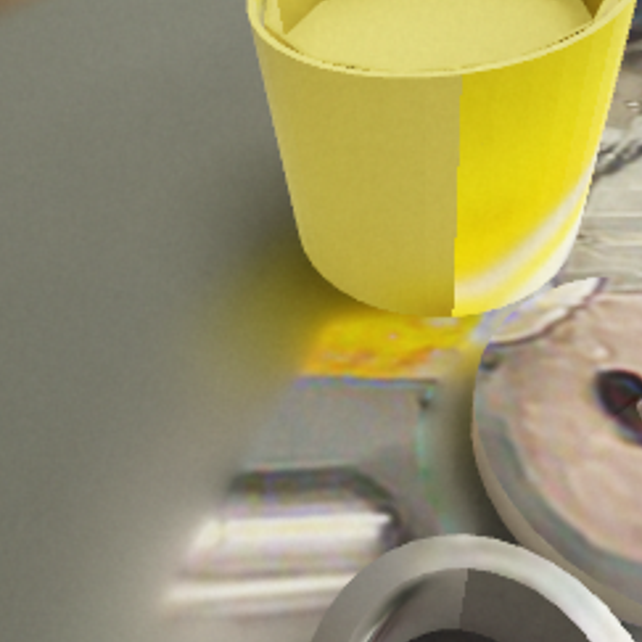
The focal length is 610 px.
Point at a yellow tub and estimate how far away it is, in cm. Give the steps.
Pixel: (402, 247)
Edges: (293, 203), (588, 190)
Apparent size = sqrt((588 - 293)^2 + (203 - 190)^2) = 295 px
True size ≈ 9.0 cm
Distance from the camera = focal length * true size / apparent size = 610 * 9.0 / 295 = 18.6 cm
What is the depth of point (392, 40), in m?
0.183
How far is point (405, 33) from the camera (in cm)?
18.5
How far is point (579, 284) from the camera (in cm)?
18.0
